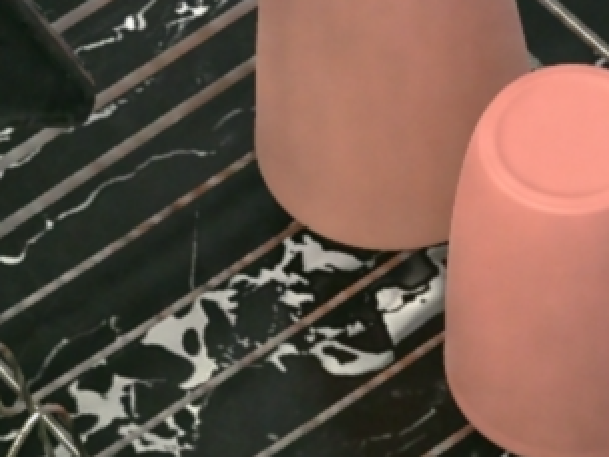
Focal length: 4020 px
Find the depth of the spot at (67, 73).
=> 1.03 m
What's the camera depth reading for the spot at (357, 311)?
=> 1.23 m
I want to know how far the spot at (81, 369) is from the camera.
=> 1.18 m
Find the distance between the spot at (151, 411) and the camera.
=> 1.21 m
